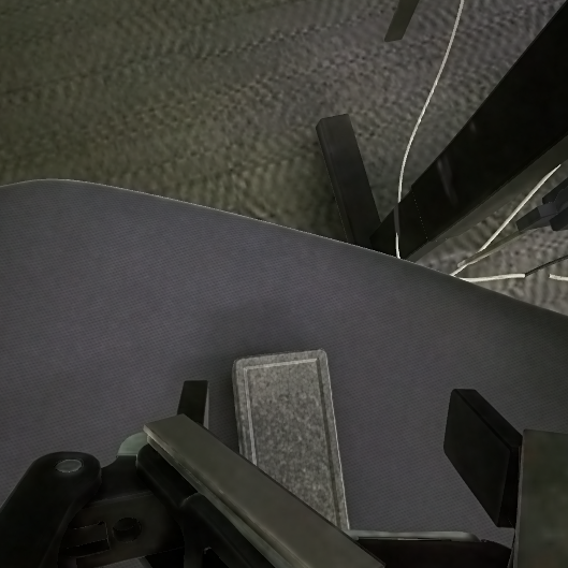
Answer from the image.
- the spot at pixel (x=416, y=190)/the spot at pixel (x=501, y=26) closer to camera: The spot at pixel (x=416, y=190)
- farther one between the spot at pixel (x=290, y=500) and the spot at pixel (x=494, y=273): The spot at pixel (x=494, y=273)
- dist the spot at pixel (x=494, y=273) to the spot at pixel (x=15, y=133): 100.3 cm
